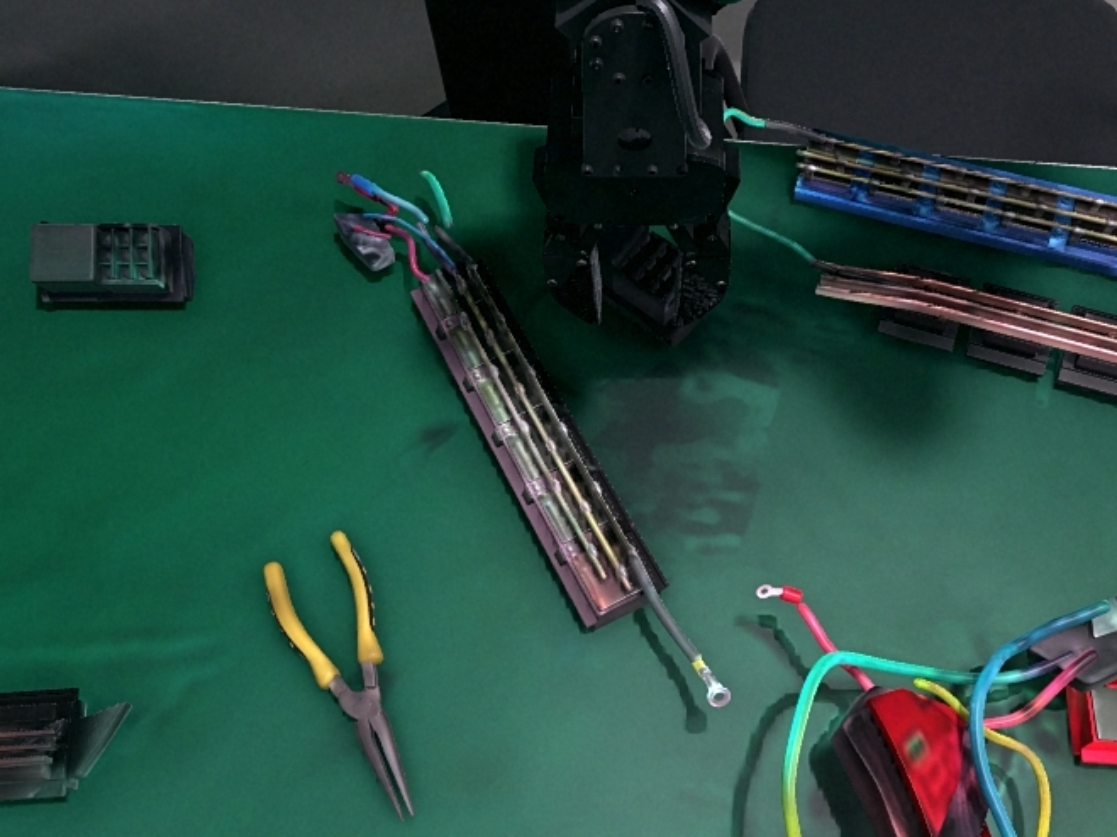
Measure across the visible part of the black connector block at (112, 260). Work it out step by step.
True span ~ 5.3 cm
Endpoints: (112, 223), (112, 301)
Span in pixels = 301 - 223 = 78 px
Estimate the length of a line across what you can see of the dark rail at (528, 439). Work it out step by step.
True span ~ 5.2 cm
Endpoints: (496, 460), (571, 413)
Span in pixels = sqrt((571 - 496)**2 + (460 - 413)**2) = 89 px
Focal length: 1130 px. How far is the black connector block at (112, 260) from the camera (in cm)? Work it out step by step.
Depth = focal length * true span / span in pixels = 1130 * 5.3 / 78 = 76.8 cm
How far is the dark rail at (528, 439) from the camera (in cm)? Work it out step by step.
Depth = focal length * true span / span in pixels = 1130 * 5.2 / 89 = 66.0 cm
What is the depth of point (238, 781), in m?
0.602
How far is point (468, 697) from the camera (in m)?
0.616
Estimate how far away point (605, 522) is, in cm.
63.2
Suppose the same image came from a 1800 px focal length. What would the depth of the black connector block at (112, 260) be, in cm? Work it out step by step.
Depth = focal length * true span / span in pixels = 1800 * 5.3 / 78 = 122.3 cm
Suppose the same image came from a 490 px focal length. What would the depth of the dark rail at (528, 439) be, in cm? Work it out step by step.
Depth = focal length * true span / span in pixels = 490 * 5.2 / 89 = 28.6 cm
